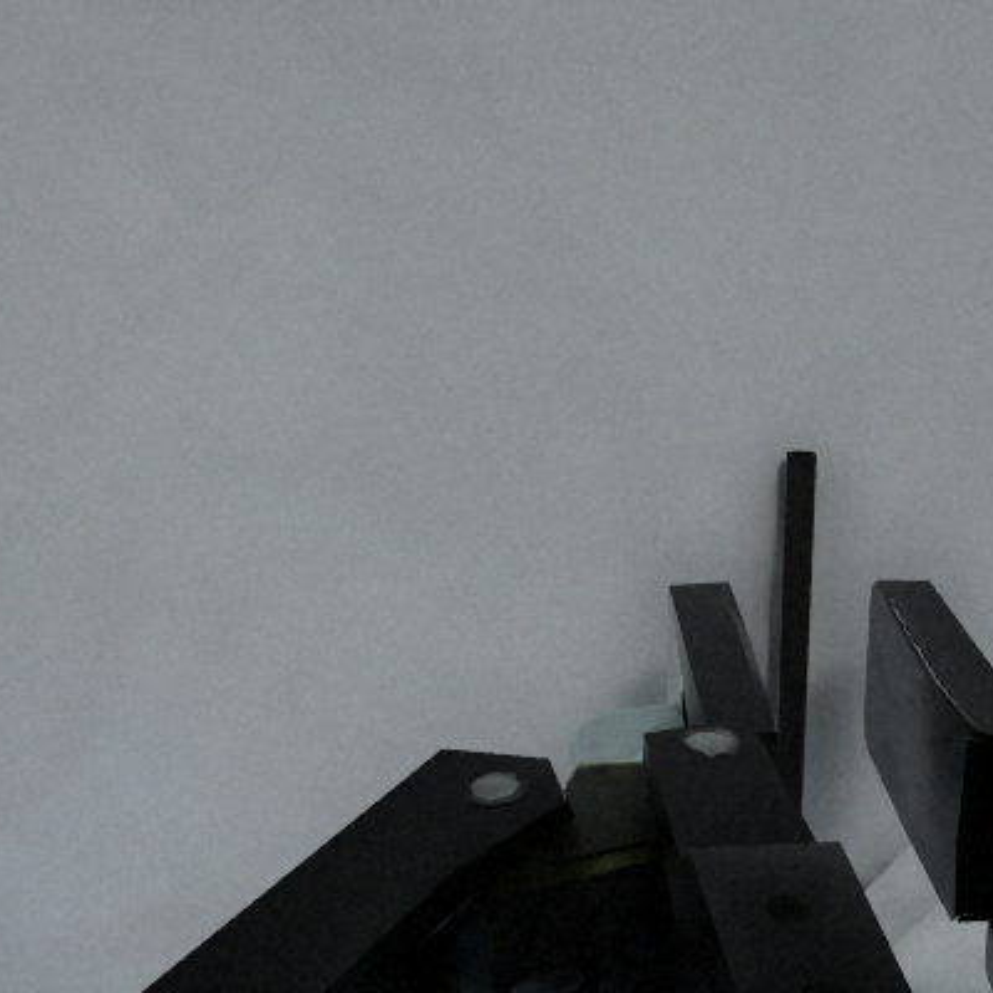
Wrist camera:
How far does the dark thin stirrer sit from the gripper fingertips? Answer: Looks like 20mm.
I need the offset from my fingertips to the surface at (x=887, y=927) along my own left/right, up/down and forward/back axes. Answer: Move 17mm to the right, 45mm down and 11mm forward.
From the hand camera, give the surface at (x=899, y=944)'s vertical offset from the gripper centerline. Answer: 49mm down relative to the gripper axis.
distance from fingertips to the surface at (x=924, y=969)? Answer: About 60mm from the surface at (x=924, y=969).
How far does the surface at (x=899, y=944) sit to either side of the jaws? Answer: Something like 20mm to the right.
